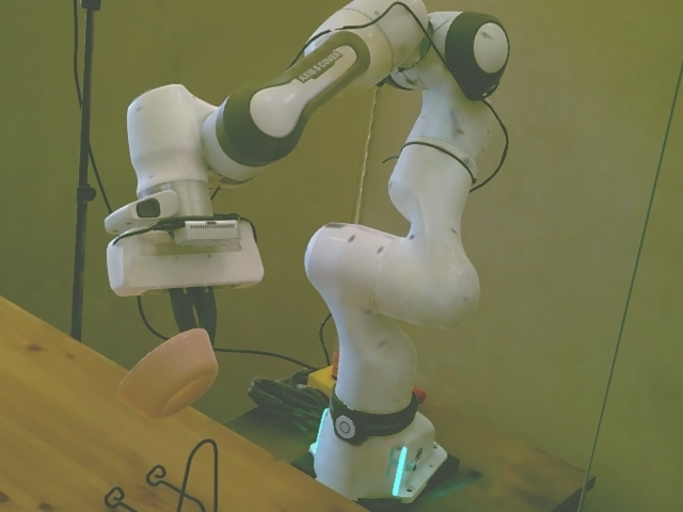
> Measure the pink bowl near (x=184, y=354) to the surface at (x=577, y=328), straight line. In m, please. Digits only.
0.91
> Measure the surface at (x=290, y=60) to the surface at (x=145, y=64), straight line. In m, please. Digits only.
0.26
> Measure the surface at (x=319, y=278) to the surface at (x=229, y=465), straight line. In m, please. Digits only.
0.30
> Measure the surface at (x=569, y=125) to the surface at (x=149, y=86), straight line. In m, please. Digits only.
0.77
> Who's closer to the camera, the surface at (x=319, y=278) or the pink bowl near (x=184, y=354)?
pink bowl near (x=184, y=354)
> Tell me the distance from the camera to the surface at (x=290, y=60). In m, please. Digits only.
2.60
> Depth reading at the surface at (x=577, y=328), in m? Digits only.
2.44
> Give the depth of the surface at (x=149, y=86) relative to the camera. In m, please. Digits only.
2.67
